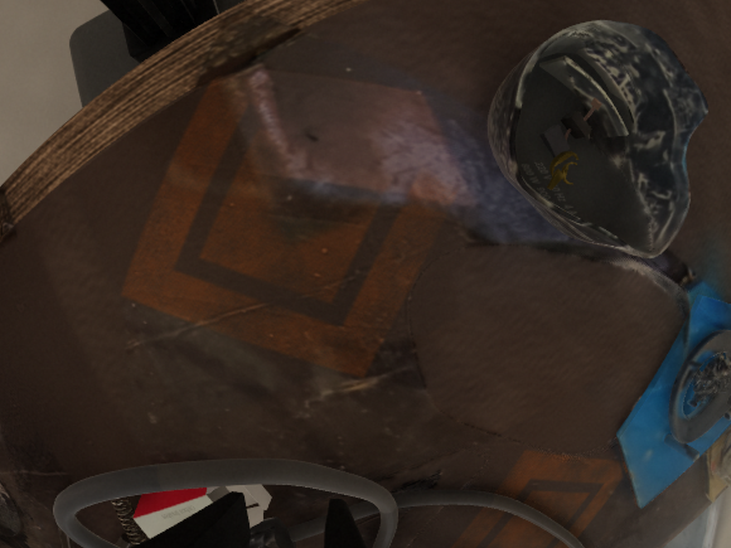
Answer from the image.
- The yellow notebook @ x=716, y=490 is it farther from camera than the grey power cord @ x=364, y=490? Format: JSON
- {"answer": true}
- What's the range from the camera to the spot at x=608, y=184 (metres)? Format: JSON
- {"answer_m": 0.162}
- What's farther from the viewpoint: the spot at x=679, y=179 or the spot at x=241, y=529? Format: JSON
- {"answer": "spot at x=679, y=179"}
- Between the spot at x=643, y=468 and the spot at x=164, y=15, which is at greater depth? Format: JSON
- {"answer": "spot at x=164, y=15"}
- How far back from the lens is the spot at x=459, y=491 (metres)? Format: JSON
- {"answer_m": 0.188}
- does the camera sit more than 0.06 meters from the spot at x=256, y=479
Format: JSON
- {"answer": true}
- If I drew a straight line from the grey power cord @ x=364, y=490 to the yellow notebook @ x=716, y=490, how long would it be (metres)? Format: JSON
- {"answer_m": 0.404}
- Q: distance between the spot at x=459, y=491 and the spot at x=679, y=179 (metres)? Format: JSON
- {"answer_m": 0.188}
